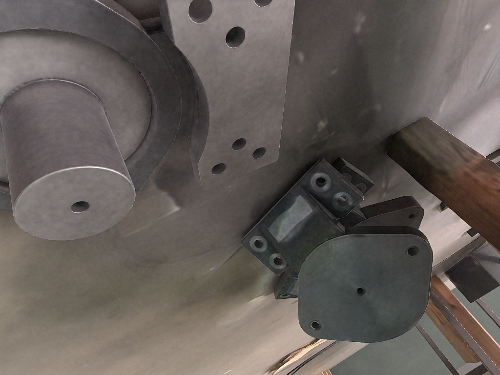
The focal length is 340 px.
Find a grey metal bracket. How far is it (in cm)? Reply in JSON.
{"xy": [385, 283], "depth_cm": 36.1}
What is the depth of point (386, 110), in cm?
37.3
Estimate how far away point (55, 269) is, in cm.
30.2
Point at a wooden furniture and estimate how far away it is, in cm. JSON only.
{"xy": [459, 176], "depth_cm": 36.8}
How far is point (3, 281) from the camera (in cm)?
28.0
